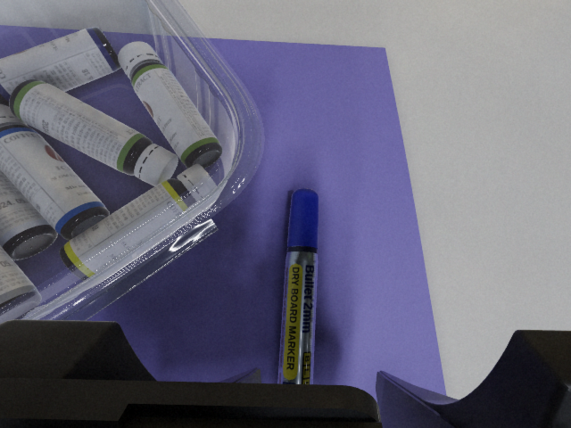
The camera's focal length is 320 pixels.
Input: Sideways and up-down adjustment to point the claw at the marker at (x=303, y=293)?
Output: left 0.009 m and up 0.020 m
Input: Would the hand remain short of the surface at (x=284, y=134) following a 0.2 m forward move along its axis? Yes or no?
Output: no
Input: Which way and how far, horizontally and vertically, to line the fingers up with the surface at (x=284, y=134)?
Output: left 0.025 m and up 0.093 m
